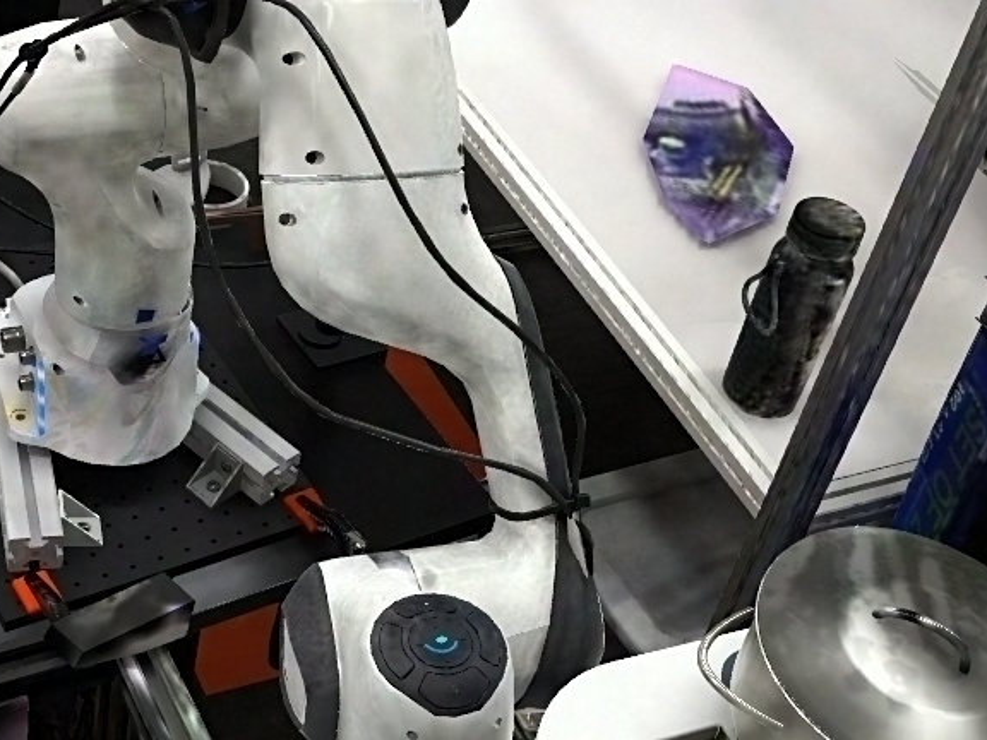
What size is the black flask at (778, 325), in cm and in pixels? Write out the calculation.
Actual span ≈ 24.6 cm
Endpoints: (742, 410), (833, 198)
Apparent span = √((833 - 742)² + (410 - 198)²) = 231 px
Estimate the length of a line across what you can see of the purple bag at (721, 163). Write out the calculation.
Actual span ≈ 18.3 cm
Endpoints: (643, 137), (784, 184)
Apparent span = √((784 - 643)² + (184 - 137)²) = 149 px
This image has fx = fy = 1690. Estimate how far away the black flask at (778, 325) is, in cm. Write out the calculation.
Depth = focal length × actual span / apparent span = 1690 × 24.6 / 231 = 180.0 cm
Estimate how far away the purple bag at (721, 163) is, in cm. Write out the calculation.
Depth = focal length × actual span / apparent span = 1690 × 18.3 / 149 = 207.6 cm
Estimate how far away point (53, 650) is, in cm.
66.6
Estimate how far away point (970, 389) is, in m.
1.574
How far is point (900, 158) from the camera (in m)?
2.198
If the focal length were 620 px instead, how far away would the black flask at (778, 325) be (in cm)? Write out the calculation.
Depth = focal length × actual span / apparent span = 620 × 24.6 / 231 = 66.0 cm
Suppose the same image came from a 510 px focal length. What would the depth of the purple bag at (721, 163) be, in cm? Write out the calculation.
Depth = focal length × actual span / apparent span = 510 × 18.3 / 149 = 62.6 cm
